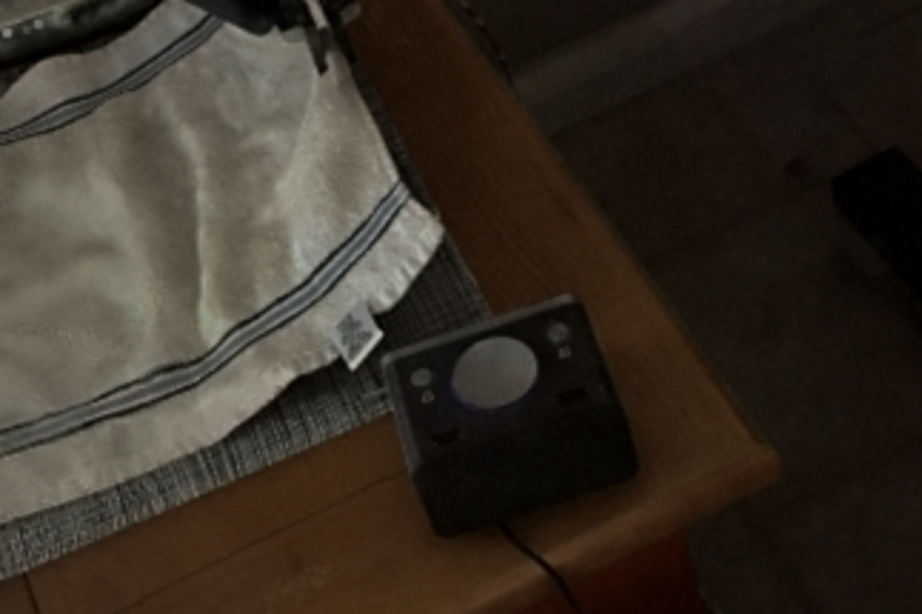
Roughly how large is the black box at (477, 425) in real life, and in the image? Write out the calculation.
True size ≈ 9.8 cm
Opposite edges: (402, 450), (613, 381)
Apparent size = √((613 − 402)² + (450 − 381)²) = 222 px
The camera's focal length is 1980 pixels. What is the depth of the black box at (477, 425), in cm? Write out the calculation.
Distance from the camera = focal length × true size ÷ apparent size = 1980 × 9.8 ÷ 222 = 87.4 cm
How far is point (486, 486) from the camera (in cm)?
88.8
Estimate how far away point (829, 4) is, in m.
2.007
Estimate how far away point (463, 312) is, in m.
1.000
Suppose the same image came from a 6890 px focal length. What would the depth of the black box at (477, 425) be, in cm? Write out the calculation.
Distance from the camera = focal length × true size ÷ apparent size = 6890 × 9.8 ÷ 222 = 304.2 cm
